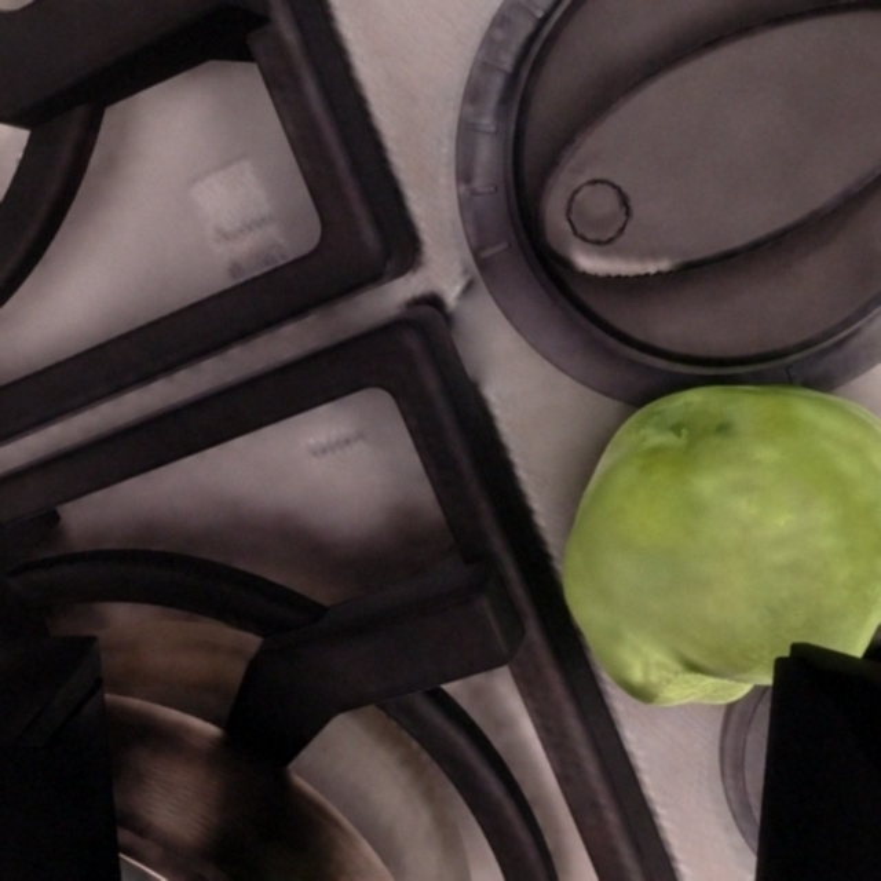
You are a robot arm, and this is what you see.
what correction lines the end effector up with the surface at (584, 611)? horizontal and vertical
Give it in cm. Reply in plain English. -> To aim the arm at the surface at (584, 611), jog it 1.5 centimeters right and 0.1 centimeters up.
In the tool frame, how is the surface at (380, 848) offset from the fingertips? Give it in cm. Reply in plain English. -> Using the gripper's own axes, the move from the fingertips to the surface at (380, 848) is 0.8 centimeters left, 4.1 centimeters down and 4.8 centimeters forward.
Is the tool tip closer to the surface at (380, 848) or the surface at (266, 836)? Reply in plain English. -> Of the surface at (380, 848) and the surface at (266, 836), the one with less distance to the fingertips is the surface at (266, 836).
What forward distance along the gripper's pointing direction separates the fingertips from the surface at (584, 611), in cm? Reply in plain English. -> The forward distance from the fingertips along the tool axis to the surface at (584, 611) is 3.0 centimeters.
